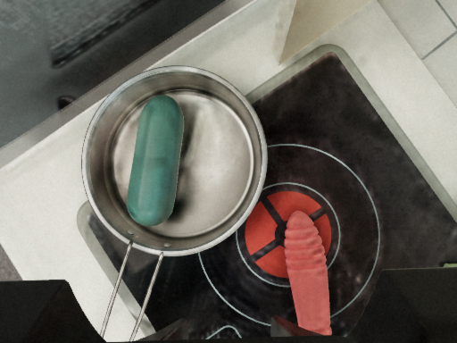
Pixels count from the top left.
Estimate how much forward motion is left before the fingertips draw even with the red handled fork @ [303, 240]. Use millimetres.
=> Still 42 mm.
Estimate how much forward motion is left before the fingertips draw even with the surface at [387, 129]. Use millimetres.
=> Still 82 mm.
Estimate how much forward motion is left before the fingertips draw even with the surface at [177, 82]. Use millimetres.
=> Still 91 mm.
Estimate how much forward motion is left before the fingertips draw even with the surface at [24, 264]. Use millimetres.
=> Still 56 mm.
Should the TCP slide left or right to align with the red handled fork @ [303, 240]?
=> The answer is right.
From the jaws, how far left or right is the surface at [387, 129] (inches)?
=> Roughly 3.8 in right.
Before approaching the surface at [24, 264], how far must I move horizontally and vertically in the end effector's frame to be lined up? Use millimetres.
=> It's 125 mm left and 12 mm down.
